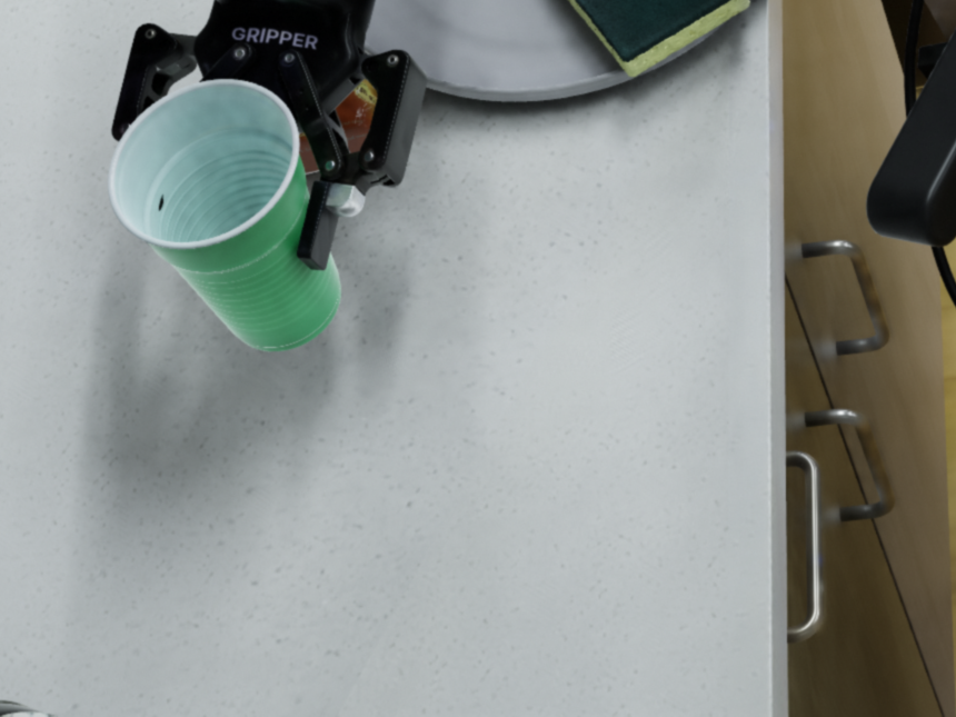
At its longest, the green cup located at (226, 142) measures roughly 0.4 feet.
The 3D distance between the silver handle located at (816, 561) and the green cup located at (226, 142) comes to 1.2 feet.
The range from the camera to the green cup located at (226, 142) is 7.1 feet.
